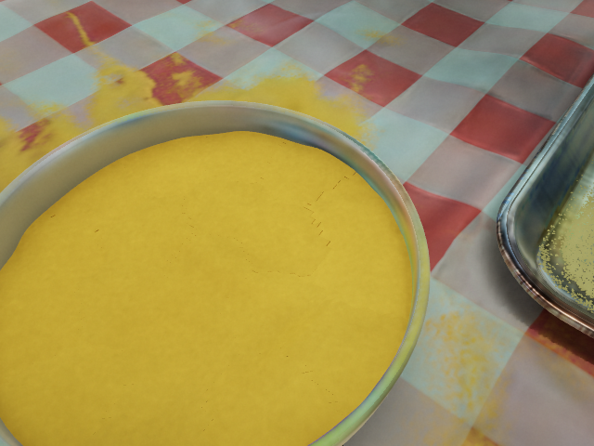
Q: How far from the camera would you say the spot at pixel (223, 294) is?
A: 0.121m
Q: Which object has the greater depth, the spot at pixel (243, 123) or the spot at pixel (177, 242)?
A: the spot at pixel (243, 123)
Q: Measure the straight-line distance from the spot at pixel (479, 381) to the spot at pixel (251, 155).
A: 0.102m
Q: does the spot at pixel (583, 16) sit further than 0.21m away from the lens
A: yes
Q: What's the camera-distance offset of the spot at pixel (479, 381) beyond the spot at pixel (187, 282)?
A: 0.021m
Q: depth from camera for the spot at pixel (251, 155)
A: 0.151m
